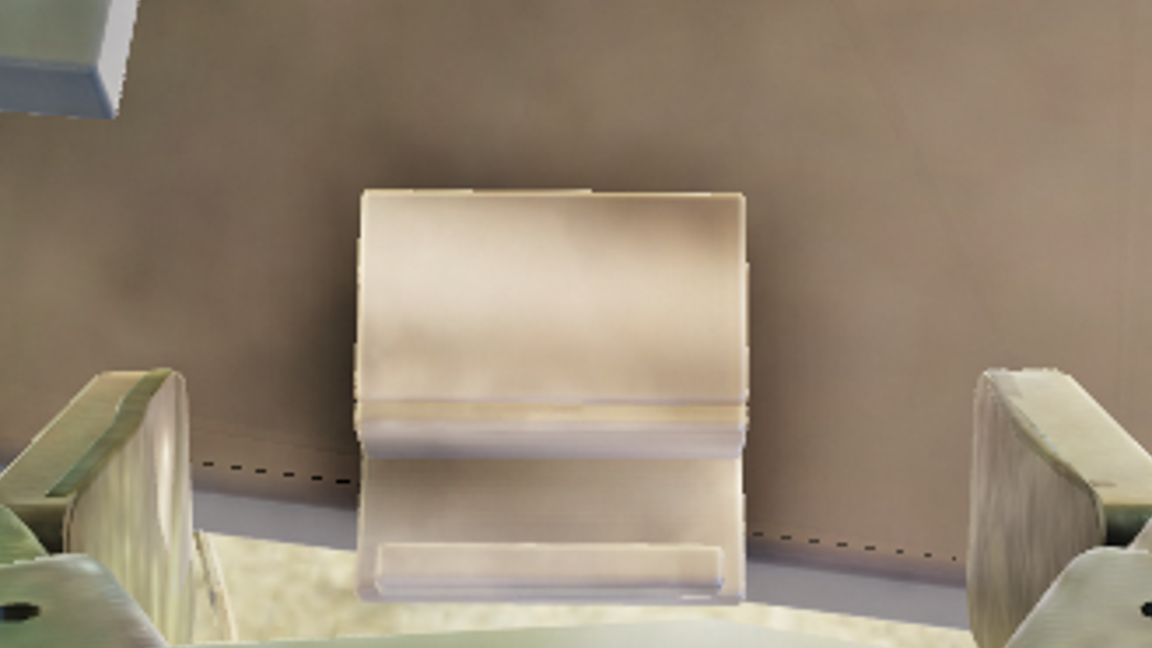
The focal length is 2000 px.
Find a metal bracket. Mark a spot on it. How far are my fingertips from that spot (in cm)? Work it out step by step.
Where the fingertips would meet: at (581, 476), depth ≈ 16.1 cm
Metal bracket: at (618, 450), depth ≈ 22.3 cm
Forward = object depth − fingertip depth = 22.3 − 16.1 = 6.2 cm
Right of the fingertips ≈ 0.4 cm
Down from the fingertips ≈ 0.3 cm
Total distance = √(forward² + right² + down²) = √(6.2² + 0.4² + 0.3²) = 6.2 cm
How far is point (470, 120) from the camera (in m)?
0.25
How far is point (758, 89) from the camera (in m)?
0.25
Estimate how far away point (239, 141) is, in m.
0.25
